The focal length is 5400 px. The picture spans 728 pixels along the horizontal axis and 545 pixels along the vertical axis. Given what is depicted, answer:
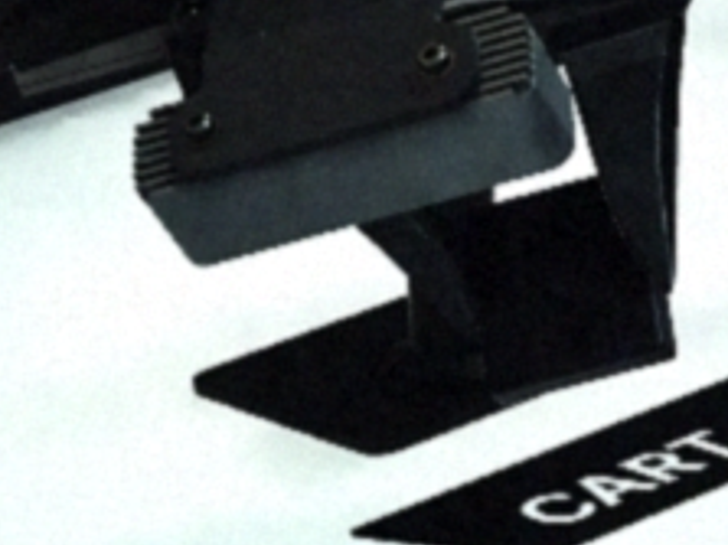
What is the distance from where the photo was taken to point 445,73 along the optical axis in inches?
37.21

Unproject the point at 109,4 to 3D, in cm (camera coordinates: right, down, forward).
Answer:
(-4.9, -5.2, 104.9)

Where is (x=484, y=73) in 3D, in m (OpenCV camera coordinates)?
(0.021, -0.035, 0.947)

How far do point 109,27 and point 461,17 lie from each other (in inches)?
4.14

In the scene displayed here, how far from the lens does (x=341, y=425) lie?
1.491 meters

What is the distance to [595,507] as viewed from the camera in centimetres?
143.0

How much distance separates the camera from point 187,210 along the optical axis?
38.00 inches

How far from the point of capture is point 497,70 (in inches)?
37.25

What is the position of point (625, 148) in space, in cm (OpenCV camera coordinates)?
(5.0, -2.4, 103.9)

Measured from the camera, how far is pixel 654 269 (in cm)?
105.7

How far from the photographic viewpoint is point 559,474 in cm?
145.3

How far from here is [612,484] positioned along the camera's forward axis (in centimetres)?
144.4

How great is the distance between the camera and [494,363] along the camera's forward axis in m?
1.066
